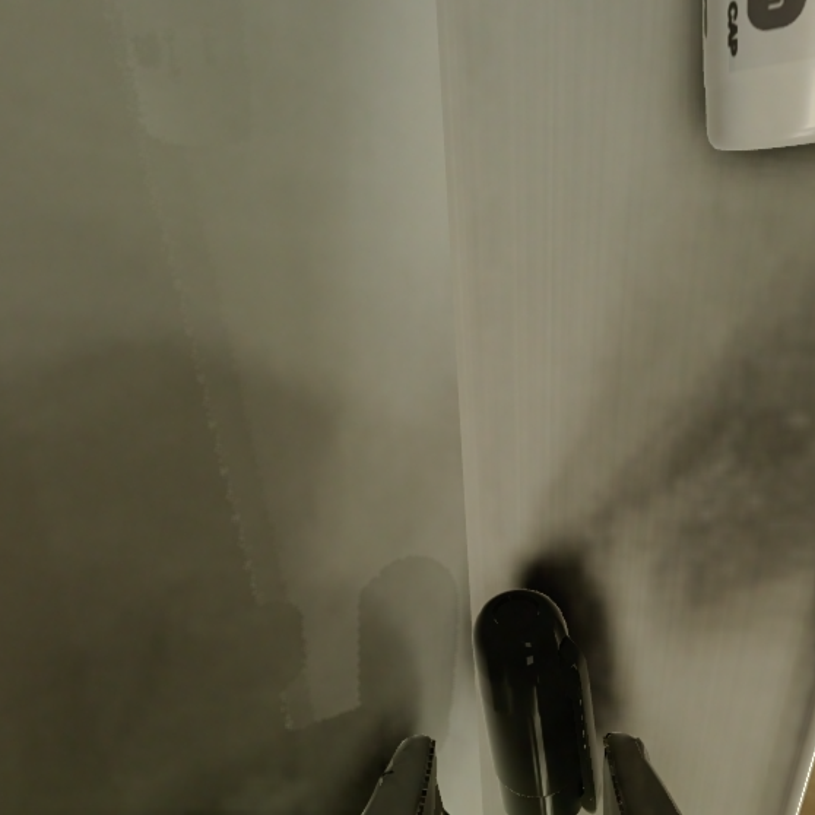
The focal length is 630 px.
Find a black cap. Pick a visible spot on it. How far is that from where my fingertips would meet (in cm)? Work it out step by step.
Where the fingertips would meet: pixel (520, 765), depth ≈ 9.1 cm
Black cap: pixel (530, 757), depth ≈ 10.1 cm
Ahead = object depth − fingertip depth = 10.1 − 9.1 = 1.0 cm
Right of the fingertips ≈ 0.2 cm
Down from the fingertips ≈ 0.5 cm
Straight-line distance = √(ahead² + right² + down²) = √(1.0² + 0.2² + 0.5²) = 1.1 cm
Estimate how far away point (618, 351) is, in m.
0.082
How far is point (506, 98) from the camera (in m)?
0.076
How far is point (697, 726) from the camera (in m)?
0.103
